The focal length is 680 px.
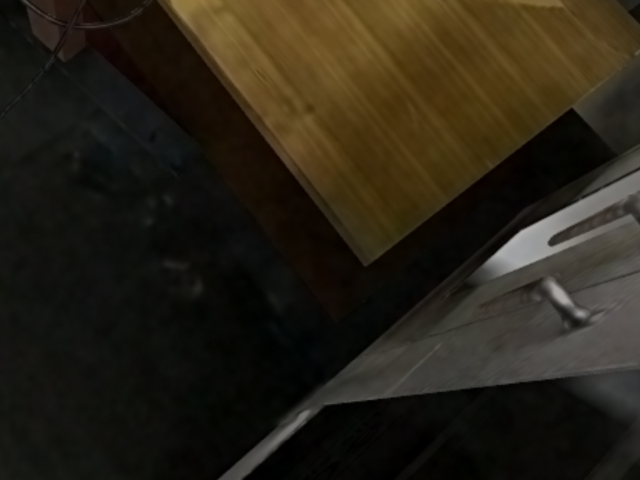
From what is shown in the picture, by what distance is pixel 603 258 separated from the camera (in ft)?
2.041

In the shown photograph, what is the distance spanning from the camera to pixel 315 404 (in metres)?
1.042

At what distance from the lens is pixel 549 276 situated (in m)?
0.522

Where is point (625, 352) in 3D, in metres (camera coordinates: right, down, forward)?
(0.168, 0.060, 0.412)

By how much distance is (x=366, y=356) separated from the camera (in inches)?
43.57

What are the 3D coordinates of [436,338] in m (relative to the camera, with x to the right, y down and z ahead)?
(0.131, 0.110, 0.833)

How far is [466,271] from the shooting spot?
3.780 ft

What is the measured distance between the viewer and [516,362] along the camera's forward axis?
1.764 feet

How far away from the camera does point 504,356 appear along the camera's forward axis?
573mm

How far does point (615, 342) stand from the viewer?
435 mm

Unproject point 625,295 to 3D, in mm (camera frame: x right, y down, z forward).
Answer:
(205, 34, 496)

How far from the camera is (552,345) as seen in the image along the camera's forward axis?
0.513 m
